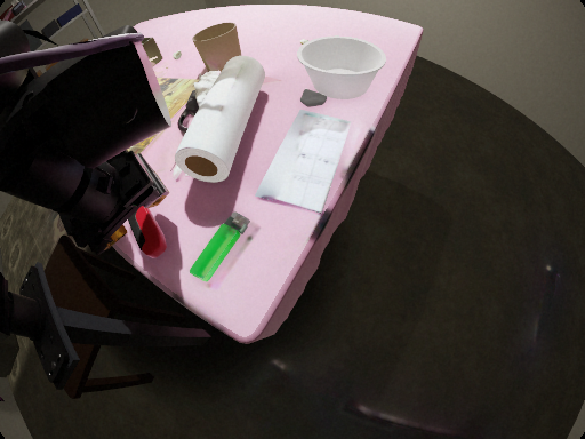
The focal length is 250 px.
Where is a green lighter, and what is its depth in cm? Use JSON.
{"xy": [241, 223], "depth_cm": 25.7}
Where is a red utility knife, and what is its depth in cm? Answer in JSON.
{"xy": [155, 246], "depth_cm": 25.0}
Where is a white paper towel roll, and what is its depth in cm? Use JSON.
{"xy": [211, 134], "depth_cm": 24.7}
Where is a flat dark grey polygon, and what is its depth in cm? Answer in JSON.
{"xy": [306, 97], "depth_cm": 33.6}
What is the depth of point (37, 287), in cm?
23.8
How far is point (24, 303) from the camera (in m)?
0.189
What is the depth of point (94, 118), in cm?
9.2
